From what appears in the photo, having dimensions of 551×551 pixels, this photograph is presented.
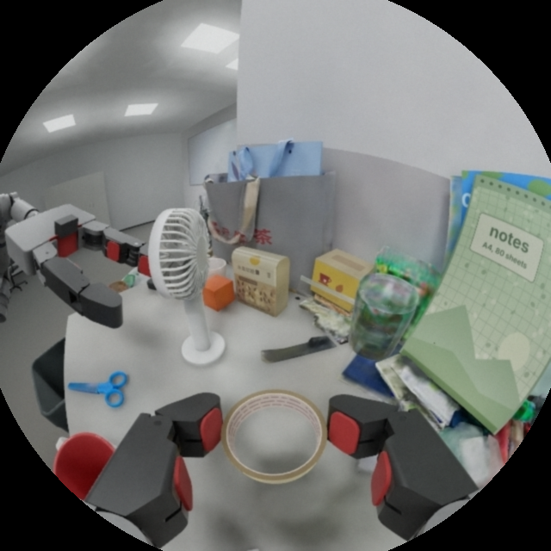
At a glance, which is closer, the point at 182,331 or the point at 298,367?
the point at 298,367

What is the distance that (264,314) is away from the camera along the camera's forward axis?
382mm

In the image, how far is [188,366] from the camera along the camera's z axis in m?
0.265

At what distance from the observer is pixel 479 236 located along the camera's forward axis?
6.80 inches

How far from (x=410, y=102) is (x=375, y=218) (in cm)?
27.4

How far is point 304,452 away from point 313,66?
2.461ft

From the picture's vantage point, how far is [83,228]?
0.240m

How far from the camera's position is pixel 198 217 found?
215 mm

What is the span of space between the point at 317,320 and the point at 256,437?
221 millimetres

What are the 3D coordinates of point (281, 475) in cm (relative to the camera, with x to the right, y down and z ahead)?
(0.4, 14.2, 9.6)

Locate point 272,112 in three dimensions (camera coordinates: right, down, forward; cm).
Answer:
(-0.9, -48.1, 47.1)

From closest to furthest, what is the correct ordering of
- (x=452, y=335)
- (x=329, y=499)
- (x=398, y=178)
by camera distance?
(x=329, y=499), (x=452, y=335), (x=398, y=178)

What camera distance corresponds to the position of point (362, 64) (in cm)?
25.3

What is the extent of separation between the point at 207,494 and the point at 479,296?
379 millimetres

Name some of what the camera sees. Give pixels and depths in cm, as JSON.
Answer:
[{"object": "blue scissors", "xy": [108, 386], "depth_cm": 19.6}, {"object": "tape roll", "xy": [228, 443], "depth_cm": 12.0}, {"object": "white desk fan", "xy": [186, 269], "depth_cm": 21.0}, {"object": "small box", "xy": [345, 269], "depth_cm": 33.6}, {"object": "clear jar", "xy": [387, 297], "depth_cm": 23.3}, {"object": "green rectangular notepad", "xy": [479, 357], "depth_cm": 14.6}]

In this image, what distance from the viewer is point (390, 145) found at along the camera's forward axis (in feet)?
1.042

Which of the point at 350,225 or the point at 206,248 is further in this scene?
the point at 350,225

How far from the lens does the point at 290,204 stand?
1.135ft
